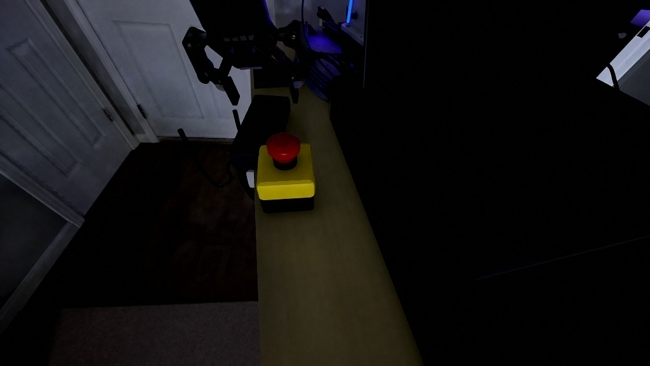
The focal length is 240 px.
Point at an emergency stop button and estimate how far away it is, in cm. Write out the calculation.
Position in the image: (277, 183)
Endpoints: (282, 132), (287, 212)
Size in pixels = sqrt((287 - 282)^2 + (212 - 132)^2) = 80 px
Actual size ≈ 10.0 cm
Depth = focal length * actual size / size in pixels = 240 * 10.0 / 80 = 30.0 cm
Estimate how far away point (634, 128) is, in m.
0.300
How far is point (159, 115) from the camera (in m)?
1.775
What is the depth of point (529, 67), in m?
0.366
